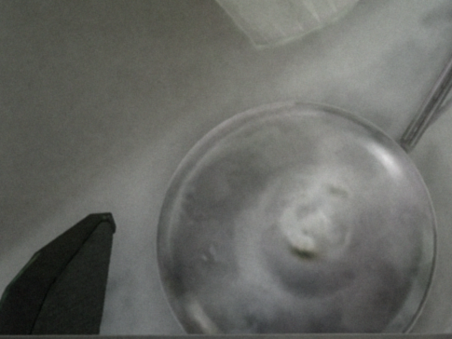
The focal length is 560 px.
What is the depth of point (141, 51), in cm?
15.4
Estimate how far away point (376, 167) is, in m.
0.132
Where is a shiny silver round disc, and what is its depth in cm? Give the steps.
Position in the image: (245, 204)
Opposite edges: (157, 217), (436, 217)
Apparent size = 436 - 157 = 279 px
Real size ~ 6.5 cm
Distance = focal length * real size / apparent size = 560 * 6.5 / 279 = 13.0 cm
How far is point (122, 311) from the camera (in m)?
0.141
